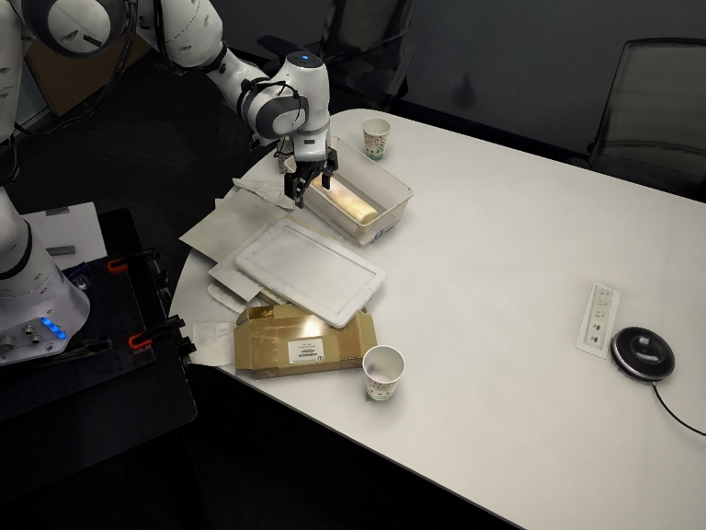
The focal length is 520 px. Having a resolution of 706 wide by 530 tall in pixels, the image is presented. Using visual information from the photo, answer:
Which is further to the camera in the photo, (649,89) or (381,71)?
(381,71)

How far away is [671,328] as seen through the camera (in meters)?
1.269

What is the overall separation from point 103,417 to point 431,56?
92.88 inches

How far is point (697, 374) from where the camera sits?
1192mm

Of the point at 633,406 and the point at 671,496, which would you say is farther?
the point at 633,406

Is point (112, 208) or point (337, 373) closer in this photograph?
point (337, 373)

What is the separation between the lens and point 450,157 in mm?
1653

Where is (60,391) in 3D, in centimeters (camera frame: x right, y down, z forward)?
(-54.3, 23.4, 95.7)

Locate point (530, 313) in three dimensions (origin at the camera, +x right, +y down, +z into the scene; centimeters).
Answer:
(44.3, 12.0, 128.4)

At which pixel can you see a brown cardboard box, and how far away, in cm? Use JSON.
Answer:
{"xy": [294, 349], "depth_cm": 113.6}

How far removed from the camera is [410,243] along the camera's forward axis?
1416mm

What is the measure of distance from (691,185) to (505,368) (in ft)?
4.253

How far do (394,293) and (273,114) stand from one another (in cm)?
56.6

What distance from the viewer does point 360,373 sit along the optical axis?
1.164m

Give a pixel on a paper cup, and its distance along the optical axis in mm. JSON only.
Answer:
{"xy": [386, 362], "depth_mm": 1117}

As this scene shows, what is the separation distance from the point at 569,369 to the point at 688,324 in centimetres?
35.7

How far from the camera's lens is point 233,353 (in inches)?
46.42

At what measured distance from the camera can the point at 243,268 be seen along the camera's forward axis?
49.35 inches

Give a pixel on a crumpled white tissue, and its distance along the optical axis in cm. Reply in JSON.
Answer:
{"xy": [269, 192], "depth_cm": 146.1}

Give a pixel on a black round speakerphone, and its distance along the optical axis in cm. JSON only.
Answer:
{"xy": [631, 349], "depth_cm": 118.7}

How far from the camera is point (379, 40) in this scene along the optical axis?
2.052 m
